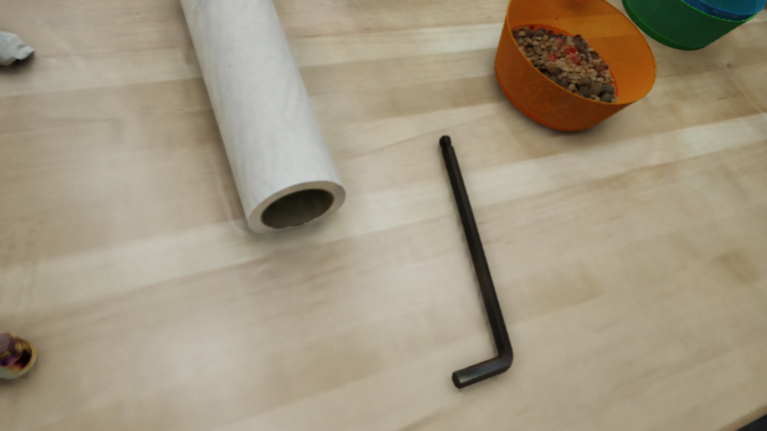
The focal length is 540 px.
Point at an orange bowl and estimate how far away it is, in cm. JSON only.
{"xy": [603, 37], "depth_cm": 43.3}
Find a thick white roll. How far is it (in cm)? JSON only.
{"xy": [252, 51], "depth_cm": 29.7}
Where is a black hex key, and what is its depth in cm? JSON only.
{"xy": [497, 324], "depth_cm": 30.5}
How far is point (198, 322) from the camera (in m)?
0.271
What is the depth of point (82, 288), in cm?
26.5
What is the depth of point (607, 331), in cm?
33.1
